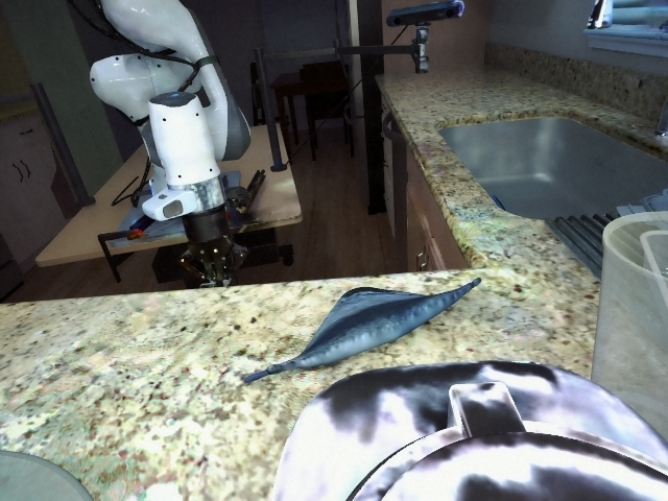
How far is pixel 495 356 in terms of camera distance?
17.23 inches

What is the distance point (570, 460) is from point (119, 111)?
1.165 m

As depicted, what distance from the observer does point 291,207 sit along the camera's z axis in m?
1.178

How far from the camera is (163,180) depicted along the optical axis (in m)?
1.095

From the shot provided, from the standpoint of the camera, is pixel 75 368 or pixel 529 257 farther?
pixel 529 257

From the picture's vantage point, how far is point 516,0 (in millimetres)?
1933

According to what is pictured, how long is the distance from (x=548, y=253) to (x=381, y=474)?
0.521m

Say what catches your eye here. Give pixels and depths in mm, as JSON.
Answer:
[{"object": "blue cloth", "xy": [370, 327], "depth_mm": 439}]

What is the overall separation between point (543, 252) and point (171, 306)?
0.532 metres

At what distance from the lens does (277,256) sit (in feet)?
5.487

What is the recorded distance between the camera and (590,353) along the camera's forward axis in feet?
1.405

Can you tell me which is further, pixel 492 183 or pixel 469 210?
pixel 492 183

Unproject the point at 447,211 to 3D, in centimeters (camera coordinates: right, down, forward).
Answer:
(20.6, -7.1, 76.1)

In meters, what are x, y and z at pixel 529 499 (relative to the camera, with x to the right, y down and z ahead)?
(0.071, 0.091, 0.152)

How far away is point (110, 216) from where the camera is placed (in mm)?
1267

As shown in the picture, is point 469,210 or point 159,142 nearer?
point 159,142

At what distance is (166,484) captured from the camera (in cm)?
35.1

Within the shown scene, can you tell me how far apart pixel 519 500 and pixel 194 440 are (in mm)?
315
